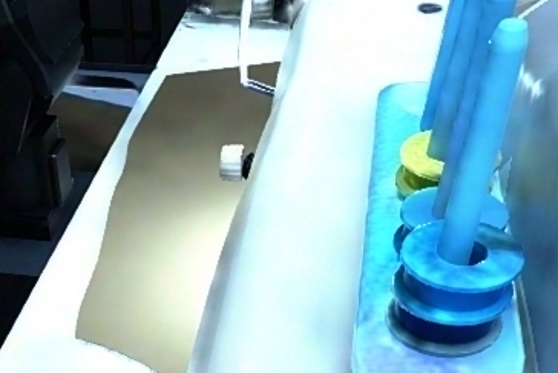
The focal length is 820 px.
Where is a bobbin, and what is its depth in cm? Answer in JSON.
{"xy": [411, 338], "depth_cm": 15.5}
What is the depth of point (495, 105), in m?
0.130
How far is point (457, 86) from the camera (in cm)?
18.0
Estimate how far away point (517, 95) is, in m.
0.193
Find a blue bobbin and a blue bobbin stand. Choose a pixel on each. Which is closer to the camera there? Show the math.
Blue bobbin: pixel (417, 283), depth ≈ 14.8 cm
Blue bobbin stand: pixel (457, 79), depth ≈ 17.9 cm
Compare the depths: 14.8 < 17.9
Answer: blue bobbin
